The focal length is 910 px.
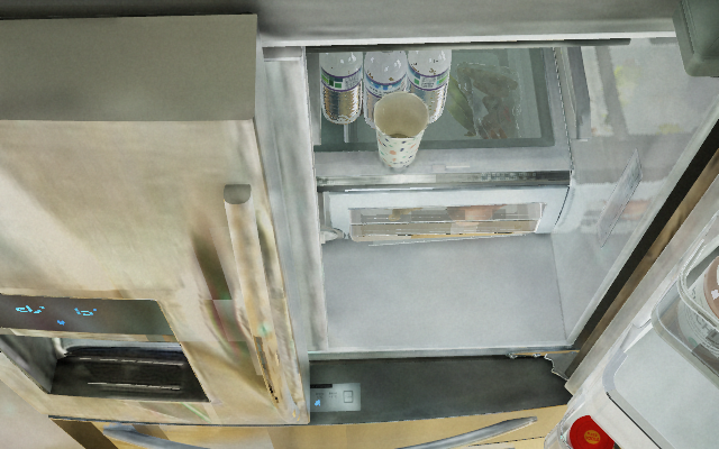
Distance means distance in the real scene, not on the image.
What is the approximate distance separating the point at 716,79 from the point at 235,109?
0.488m

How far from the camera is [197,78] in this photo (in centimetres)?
69.3

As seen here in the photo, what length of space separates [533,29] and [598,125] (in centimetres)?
55.3

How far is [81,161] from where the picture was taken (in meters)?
0.727

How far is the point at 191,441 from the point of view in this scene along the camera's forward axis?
5.243 feet

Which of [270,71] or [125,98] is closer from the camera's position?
[125,98]

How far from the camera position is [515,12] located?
0.752 m

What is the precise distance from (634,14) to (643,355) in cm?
56.4

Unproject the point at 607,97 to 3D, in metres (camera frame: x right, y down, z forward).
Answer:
(0.339, -0.175, 1.243)

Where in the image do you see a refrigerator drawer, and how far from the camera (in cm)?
(490, 218), 151.5 cm

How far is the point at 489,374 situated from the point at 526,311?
124 mm

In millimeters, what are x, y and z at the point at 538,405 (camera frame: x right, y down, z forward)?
(298, 302, 1513)

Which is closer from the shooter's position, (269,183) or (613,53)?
(269,183)

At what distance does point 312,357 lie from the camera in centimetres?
153.4

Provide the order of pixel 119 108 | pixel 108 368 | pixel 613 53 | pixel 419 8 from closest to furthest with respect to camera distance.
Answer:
1. pixel 119 108
2. pixel 419 8
3. pixel 613 53
4. pixel 108 368

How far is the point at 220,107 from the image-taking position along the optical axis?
2.234ft

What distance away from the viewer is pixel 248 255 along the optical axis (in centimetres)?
80.3

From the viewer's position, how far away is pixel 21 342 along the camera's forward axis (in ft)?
4.113
